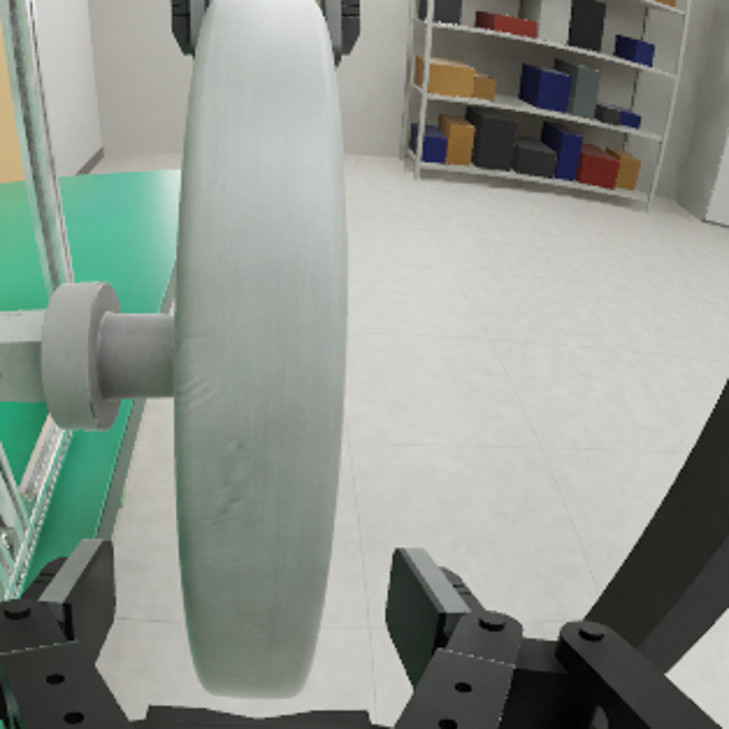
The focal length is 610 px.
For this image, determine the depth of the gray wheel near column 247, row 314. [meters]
0.119 m
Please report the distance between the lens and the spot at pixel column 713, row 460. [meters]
0.747 m
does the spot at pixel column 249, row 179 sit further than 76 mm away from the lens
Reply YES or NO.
YES
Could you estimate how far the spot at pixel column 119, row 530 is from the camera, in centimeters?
135.0 cm
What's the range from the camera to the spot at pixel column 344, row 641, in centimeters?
119.9 cm
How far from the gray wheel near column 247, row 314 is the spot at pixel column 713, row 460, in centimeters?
81.8 cm
